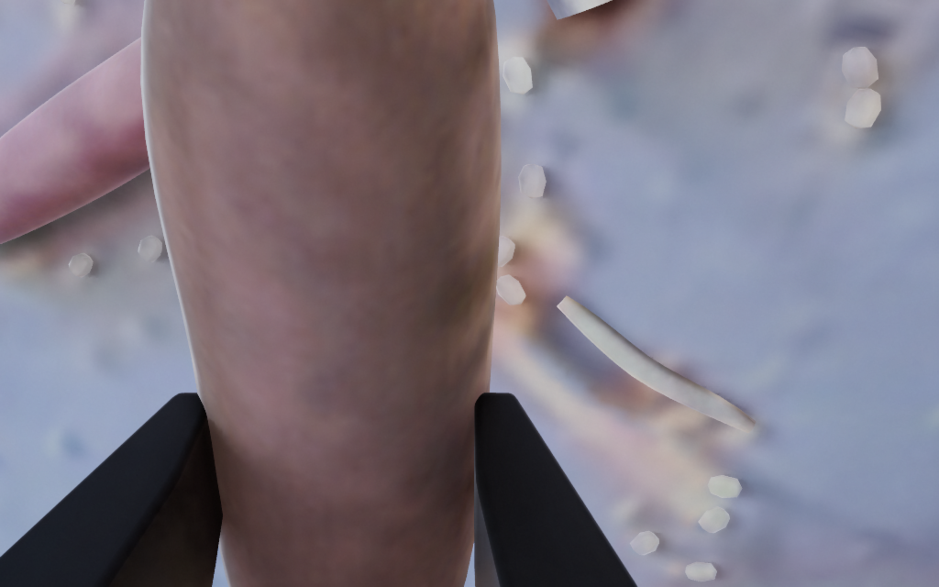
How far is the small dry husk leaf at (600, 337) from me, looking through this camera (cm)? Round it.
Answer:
28
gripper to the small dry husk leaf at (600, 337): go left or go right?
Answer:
right
